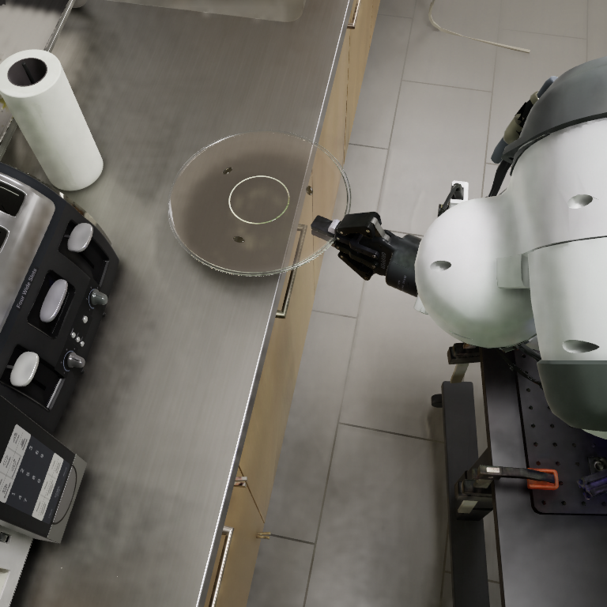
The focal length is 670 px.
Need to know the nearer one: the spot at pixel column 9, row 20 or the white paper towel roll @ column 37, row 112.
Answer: The white paper towel roll @ column 37, row 112
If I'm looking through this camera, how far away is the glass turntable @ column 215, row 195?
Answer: 0.976 m
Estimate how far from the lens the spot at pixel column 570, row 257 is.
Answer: 0.356 m
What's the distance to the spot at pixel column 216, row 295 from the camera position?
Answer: 0.928 m
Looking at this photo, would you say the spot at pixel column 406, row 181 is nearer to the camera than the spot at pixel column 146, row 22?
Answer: No
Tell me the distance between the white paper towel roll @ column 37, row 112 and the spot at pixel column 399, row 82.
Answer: 1.633 m
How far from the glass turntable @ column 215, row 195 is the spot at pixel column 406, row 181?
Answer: 1.214 m
